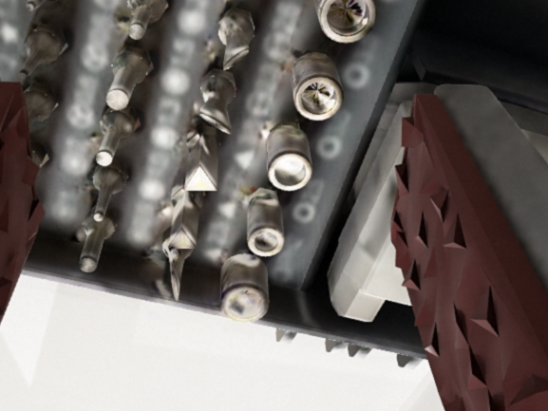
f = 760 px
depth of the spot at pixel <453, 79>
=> 93 mm
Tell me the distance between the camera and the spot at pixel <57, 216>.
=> 111 mm
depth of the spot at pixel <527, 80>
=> 101 mm
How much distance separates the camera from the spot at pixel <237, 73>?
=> 100 mm
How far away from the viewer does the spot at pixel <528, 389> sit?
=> 43 mm
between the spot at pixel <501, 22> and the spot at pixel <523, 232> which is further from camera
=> the spot at pixel <501, 22>
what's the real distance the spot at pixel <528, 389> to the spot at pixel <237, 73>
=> 66 mm
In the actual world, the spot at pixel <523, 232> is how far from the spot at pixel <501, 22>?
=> 63 mm
